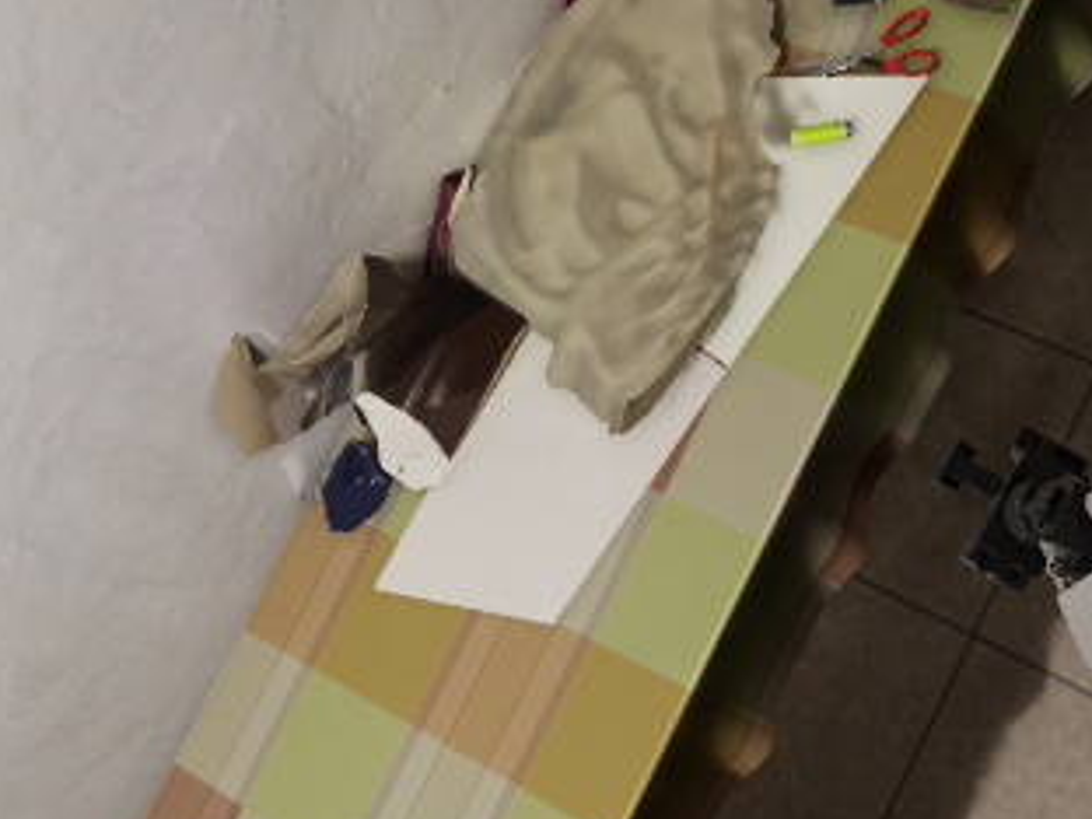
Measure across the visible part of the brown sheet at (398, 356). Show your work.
True size ≈ 33.6 cm
Edges: (224, 353), (513, 358)
Apparent size = √((513 − 224)² + (358 − 353)²) = 289 px
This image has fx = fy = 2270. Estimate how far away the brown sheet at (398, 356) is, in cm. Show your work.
Depth = focal length × true size / apparent size = 2270 × 33.6 / 289 = 263.9 cm
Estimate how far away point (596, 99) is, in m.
2.623
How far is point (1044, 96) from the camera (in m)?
2.539
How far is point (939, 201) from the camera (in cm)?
243.3
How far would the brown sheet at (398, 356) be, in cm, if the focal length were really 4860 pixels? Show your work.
Depth = focal length × true size / apparent size = 4860 × 33.6 / 289 = 565.0 cm
